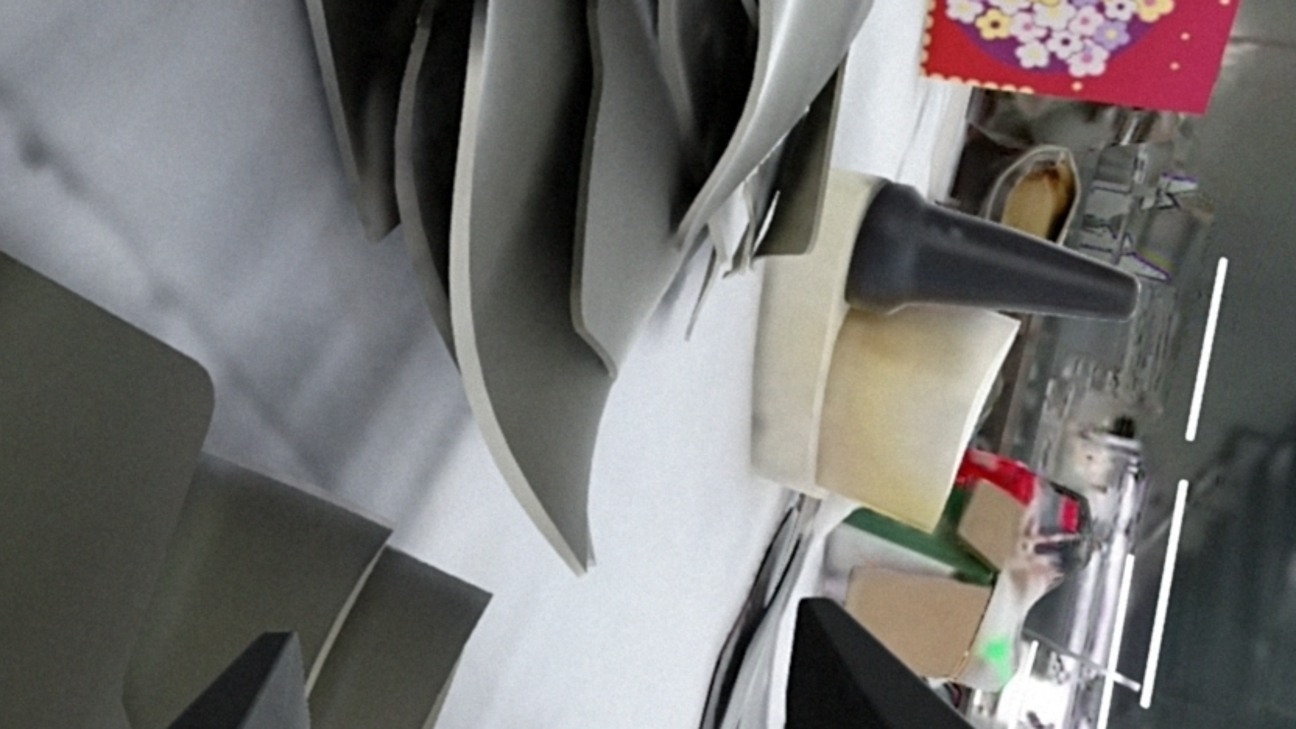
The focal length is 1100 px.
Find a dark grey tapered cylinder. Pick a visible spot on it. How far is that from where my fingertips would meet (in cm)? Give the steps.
Where the fingertips would meet: pixel (546, 665), depth ≈ 10.0 cm
Dark grey tapered cylinder: pixel (1066, 282), depth ≈ 52.9 cm
Forward = object depth - fingertip depth = 52.9 - 10.0 = 42.9 cm
Right of the fingertips ≈ 25.2 cm
Down from the fingertips ≈ -3.0 cm
Total distance = √(forward² + right² + down²) = √(42.9² + 25.2² + (-3.0)²) = 49.8 cm
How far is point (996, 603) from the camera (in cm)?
102.8
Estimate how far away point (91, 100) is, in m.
0.152
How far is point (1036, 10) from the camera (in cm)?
81.4
